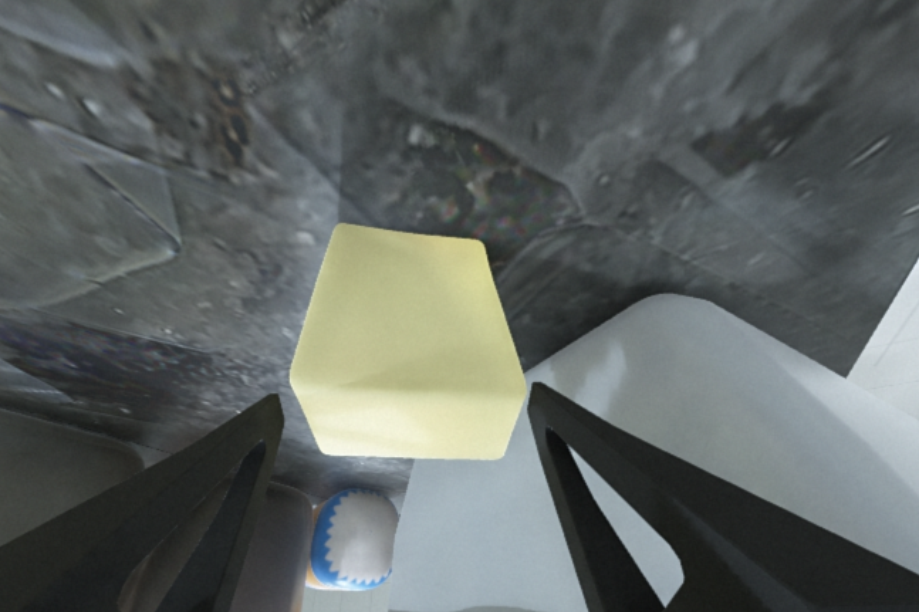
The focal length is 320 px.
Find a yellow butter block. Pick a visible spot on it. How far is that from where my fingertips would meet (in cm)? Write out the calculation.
Where the fingertips would meet: pixel (406, 402), depth ≈ 11.3 cm
Yellow butter block: pixel (364, 352), depth ≈ 9.7 cm
Forward = object depth − fingertip depth = 9.7 − 11.3 = -1.6 cm
Right of the fingertips ≈ -1.3 cm
Down from the fingertips ≈ -2.0 cm
Distance = √(forward² + right² + down²) = √((-1.6)² + (-1.3)² + (-2.0)²) = 2.9 cm
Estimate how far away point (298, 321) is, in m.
0.206
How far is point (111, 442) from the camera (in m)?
0.365
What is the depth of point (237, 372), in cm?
25.7
